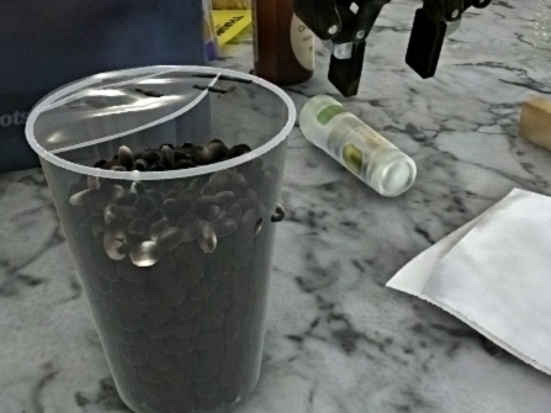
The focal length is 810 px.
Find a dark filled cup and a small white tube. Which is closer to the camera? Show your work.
Dark filled cup: at (195, 248), depth: about 27.0 cm
Small white tube: at (376, 168), depth: about 46.6 cm
Compare the depths: 27.0 < 46.6
Answer: dark filled cup
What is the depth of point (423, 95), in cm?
61.4
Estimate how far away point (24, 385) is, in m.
0.341
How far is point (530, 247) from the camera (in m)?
0.415
